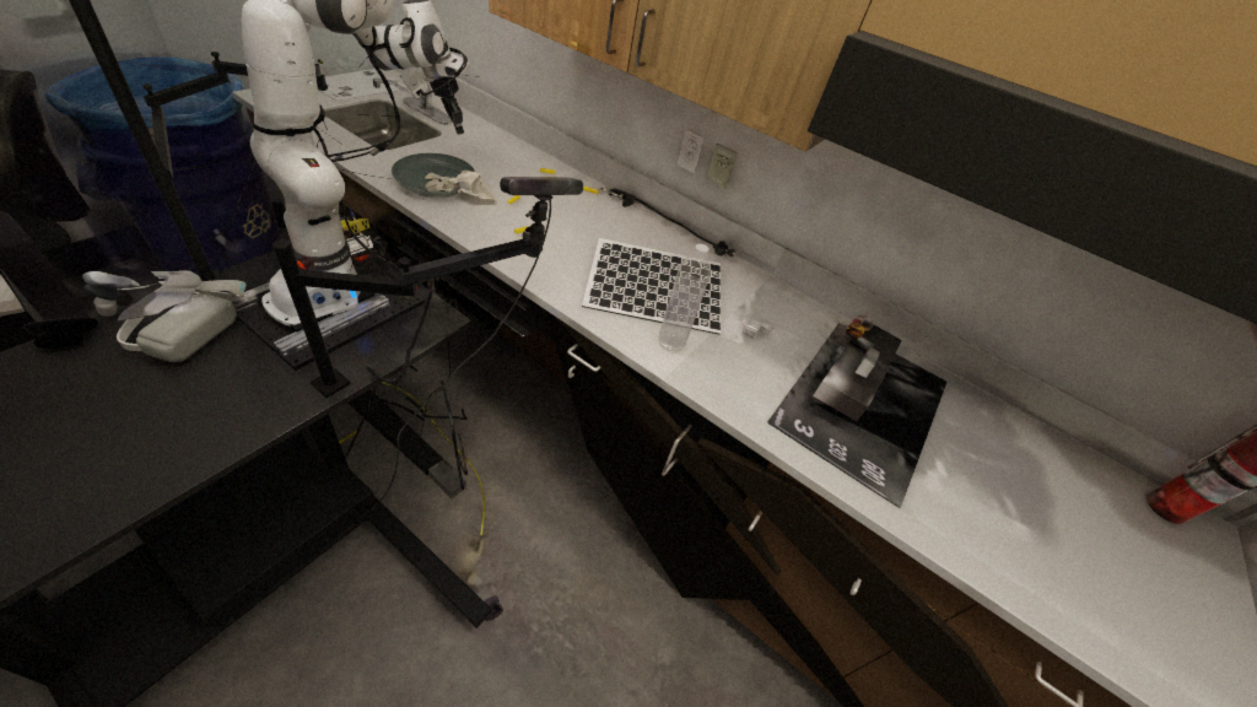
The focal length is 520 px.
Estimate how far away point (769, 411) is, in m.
1.210
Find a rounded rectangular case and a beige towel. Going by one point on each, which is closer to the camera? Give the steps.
Rounded rectangular case: pixel (194, 330), depth ~ 113.2 cm
Beige towel: pixel (475, 189), depth ~ 159.3 cm
Depths: 113.2 < 159.3
Answer: rounded rectangular case
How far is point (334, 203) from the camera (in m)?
1.075
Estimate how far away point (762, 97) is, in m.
1.047
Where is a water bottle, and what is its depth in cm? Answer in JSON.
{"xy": [691, 292], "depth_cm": 115.3}
